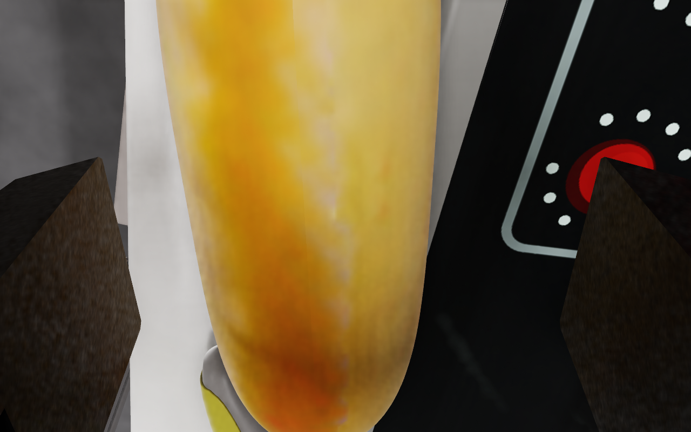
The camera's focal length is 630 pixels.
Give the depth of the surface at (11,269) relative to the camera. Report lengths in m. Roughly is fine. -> ~0.05 metres
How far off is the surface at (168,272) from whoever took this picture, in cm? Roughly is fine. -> ~12 centimetres
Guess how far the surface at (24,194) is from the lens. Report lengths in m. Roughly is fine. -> ~0.06 metres
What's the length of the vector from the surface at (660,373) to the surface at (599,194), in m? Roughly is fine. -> ~0.02 metres
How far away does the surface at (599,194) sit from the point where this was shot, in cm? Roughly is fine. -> ~7 centimetres
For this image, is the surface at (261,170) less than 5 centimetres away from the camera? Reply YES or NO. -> NO
